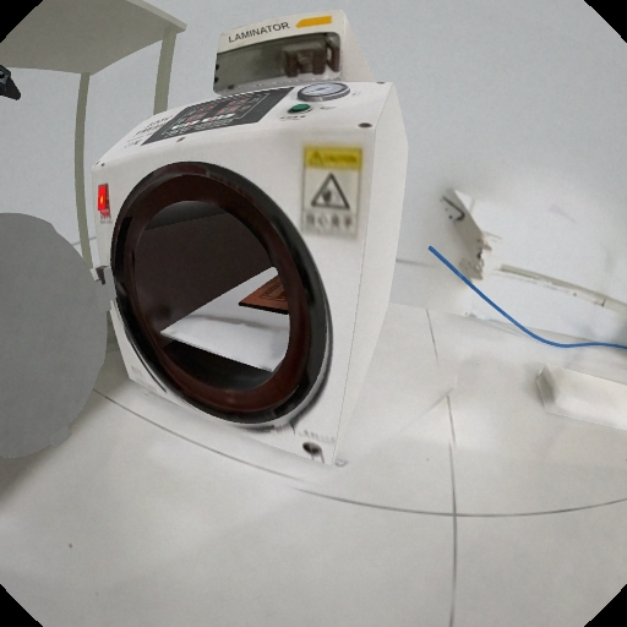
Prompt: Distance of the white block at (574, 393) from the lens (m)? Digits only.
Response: 0.299

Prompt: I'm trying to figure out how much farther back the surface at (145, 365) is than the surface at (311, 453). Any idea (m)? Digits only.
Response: 0.049

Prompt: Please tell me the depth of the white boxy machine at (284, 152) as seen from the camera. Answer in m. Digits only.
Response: 0.154

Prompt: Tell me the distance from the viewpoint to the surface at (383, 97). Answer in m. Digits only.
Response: 0.156

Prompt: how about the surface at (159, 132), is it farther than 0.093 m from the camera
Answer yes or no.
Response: yes

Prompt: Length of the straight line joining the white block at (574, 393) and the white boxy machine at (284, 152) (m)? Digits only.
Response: 0.501

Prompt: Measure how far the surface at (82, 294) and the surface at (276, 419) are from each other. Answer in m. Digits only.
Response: 0.227

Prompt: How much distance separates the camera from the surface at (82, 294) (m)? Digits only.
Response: 0.215

